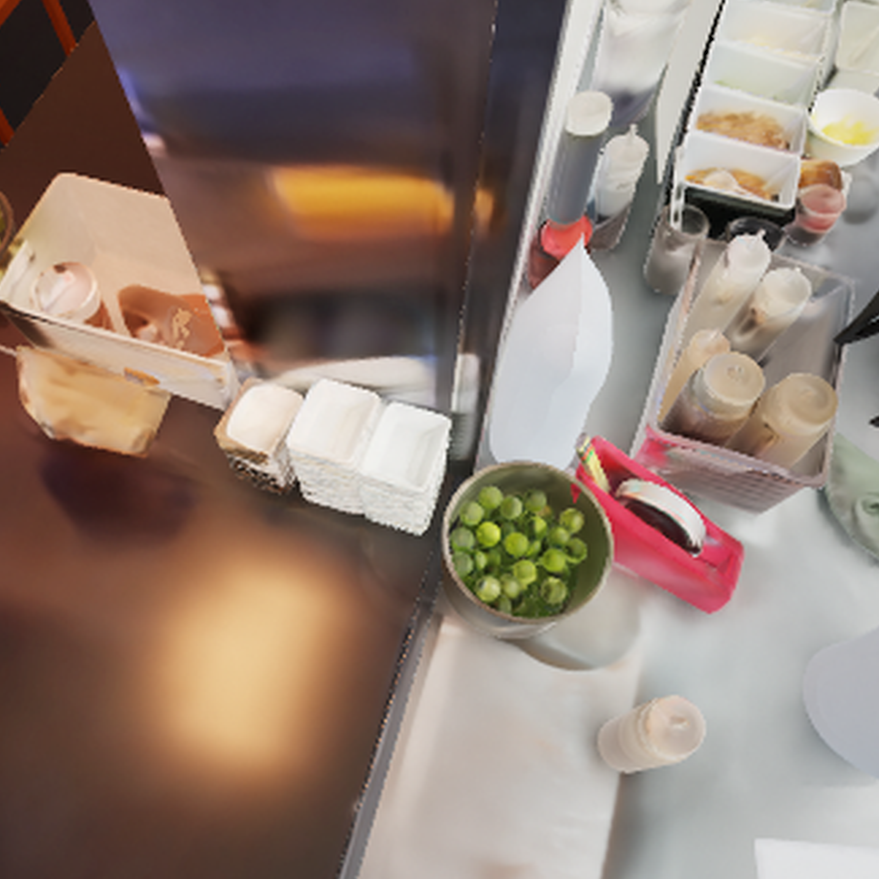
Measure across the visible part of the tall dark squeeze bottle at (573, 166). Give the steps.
True span ≈ 14.8 cm
Endpoints: (559, 224), (592, 92)
Apparent span = sqrt((592 - 559)^2 + (224 - 92)^2) = 136 px
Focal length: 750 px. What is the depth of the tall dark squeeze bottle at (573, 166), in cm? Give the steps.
Depth = focal length * true span / apparent span = 750 * 14.8 / 136 = 81.6 cm
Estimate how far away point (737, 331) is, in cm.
80.7
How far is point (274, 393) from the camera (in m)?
0.731
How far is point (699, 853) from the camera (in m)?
0.680
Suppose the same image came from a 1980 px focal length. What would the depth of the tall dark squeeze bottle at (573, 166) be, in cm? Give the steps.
Depth = focal length * true span / apparent span = 1980 * 14.8 / 136 = 215.5 cm
